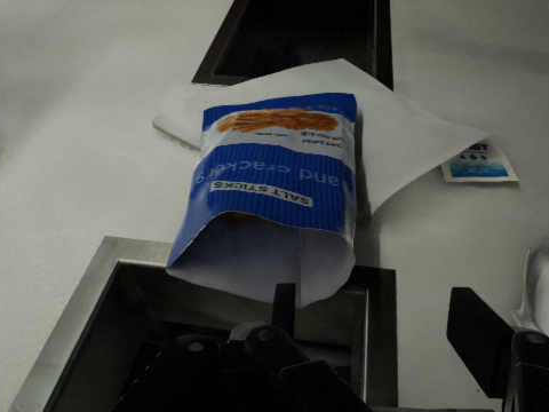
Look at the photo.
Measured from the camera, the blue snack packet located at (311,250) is 26.2 cm away.
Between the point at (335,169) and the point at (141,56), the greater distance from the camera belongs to the point at (141,56).
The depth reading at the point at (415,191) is 30.4 cm.
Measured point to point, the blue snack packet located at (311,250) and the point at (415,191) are 9.7 cm apart.
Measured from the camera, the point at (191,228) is 22.5 cm away.
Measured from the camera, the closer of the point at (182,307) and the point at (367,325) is the point at (367,325).
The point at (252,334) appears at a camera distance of 11.8 cm.
